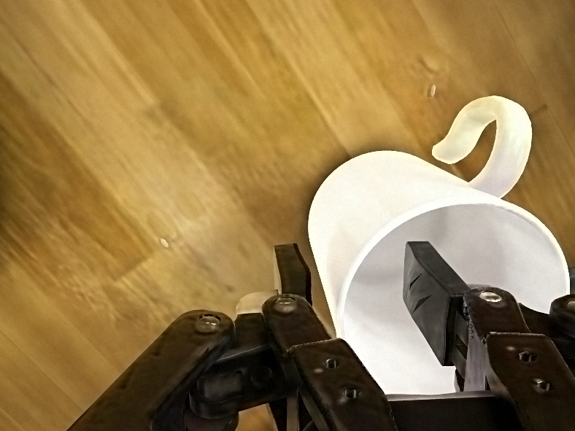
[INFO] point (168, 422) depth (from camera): 9.7 centimeters
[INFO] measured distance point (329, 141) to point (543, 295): 10.1 centimeters
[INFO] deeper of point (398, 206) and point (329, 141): point (329, 141)
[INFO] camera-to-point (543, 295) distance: 17.4 centimeters
